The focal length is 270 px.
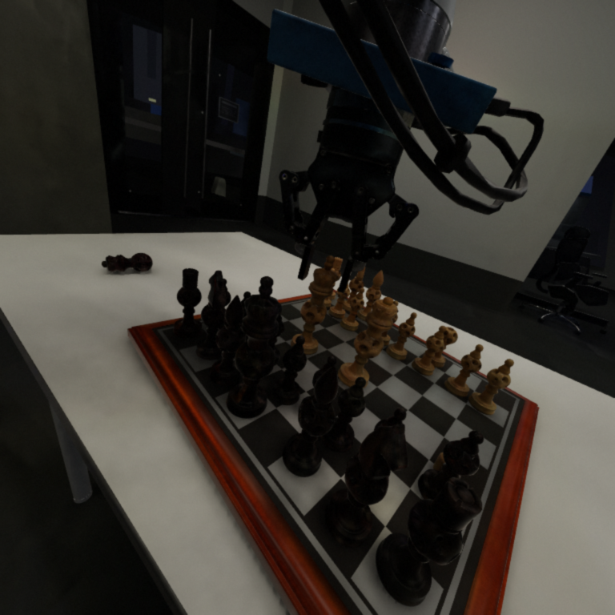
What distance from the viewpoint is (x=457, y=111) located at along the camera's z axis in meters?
0.148

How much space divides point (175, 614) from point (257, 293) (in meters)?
0.399

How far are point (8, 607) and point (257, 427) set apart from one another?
87.3cm

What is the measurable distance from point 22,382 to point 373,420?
55.59 inches

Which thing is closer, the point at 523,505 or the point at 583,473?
the point at 523,505

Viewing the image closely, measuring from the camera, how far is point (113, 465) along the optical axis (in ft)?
0.619

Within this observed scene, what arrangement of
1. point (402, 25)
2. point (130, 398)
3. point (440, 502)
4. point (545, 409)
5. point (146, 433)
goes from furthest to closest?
point (545, 409), point (130, 398), point (146, 433), point (402, 25), point (440, 502)

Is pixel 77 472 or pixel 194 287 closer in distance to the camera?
pixel 194 287

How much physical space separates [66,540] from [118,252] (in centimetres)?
75.6

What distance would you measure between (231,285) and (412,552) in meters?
0.443

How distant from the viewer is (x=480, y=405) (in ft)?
0.997

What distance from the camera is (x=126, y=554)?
679 mm

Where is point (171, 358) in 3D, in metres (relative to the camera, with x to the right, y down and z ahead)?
(-0.137, 0.051, 0.269)

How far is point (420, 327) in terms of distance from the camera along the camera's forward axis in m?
0.525

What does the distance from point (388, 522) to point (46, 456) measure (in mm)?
1129

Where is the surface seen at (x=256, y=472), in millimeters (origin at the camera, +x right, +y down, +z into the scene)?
(-36, 117, 189)

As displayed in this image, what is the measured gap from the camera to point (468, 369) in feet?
1.020

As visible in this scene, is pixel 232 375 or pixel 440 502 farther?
pixel 232 375

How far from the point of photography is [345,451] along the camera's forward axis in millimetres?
218

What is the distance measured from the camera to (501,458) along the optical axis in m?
0.252

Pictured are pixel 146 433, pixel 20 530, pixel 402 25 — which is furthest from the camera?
pixel 20 530

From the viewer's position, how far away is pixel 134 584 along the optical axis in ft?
2.093

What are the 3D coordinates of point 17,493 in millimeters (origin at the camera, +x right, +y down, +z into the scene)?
(-800, 513, 736)
